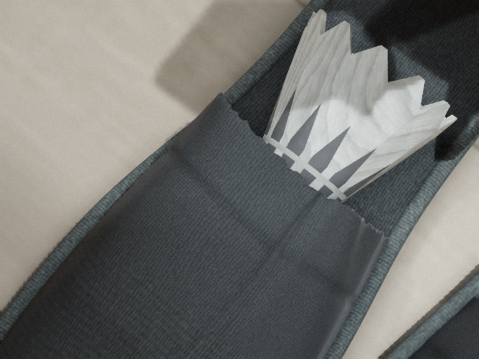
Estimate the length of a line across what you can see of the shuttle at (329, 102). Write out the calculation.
Actual size ≈ 5.1 cm
Endpoints: (288, 69), (402, 161)
Size in the image = √((402 − 288)² + (161 − 69)²) = 146 px
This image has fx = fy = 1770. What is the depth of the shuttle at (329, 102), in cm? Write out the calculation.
Depth = focal length × actual size ÷ size in the image = 1770 × 5.1 ÷ 146 = 61.8 cm
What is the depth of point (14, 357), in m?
0.600
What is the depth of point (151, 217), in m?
0.589
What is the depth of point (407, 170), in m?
0.651
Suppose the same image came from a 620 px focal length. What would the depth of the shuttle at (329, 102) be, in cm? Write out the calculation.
Depth = focal length × actual size ÷ size in the image = 620 × 5.1 ÷ 146 = 21.7 cm
